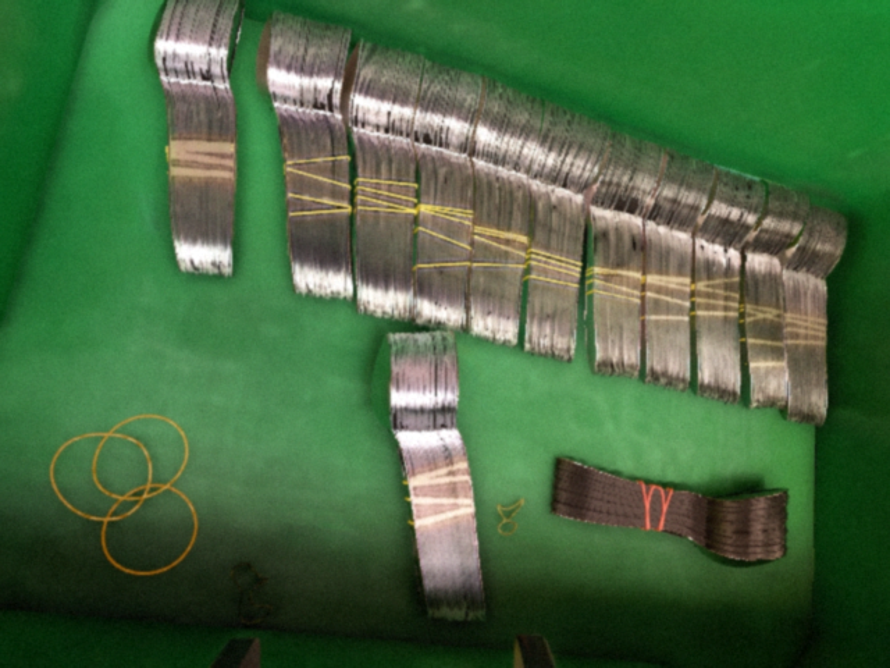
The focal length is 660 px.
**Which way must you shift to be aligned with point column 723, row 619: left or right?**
Should be right.

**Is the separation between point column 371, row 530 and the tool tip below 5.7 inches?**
no

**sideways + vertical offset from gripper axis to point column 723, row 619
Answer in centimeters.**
Go 21.6 centimeters to the right and 13.6 centimeters down.

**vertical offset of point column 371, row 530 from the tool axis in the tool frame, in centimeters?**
Shift 5.2 centimeters down.

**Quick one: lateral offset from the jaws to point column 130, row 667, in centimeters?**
13.3 centimeters to the left.

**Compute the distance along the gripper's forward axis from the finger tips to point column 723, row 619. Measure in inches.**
12.9 inches.

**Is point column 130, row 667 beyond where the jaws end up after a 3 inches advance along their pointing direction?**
yes

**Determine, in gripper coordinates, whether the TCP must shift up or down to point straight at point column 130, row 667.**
To aim directly at point column 130, row 667, the end effector must shift, in its own frame, down.

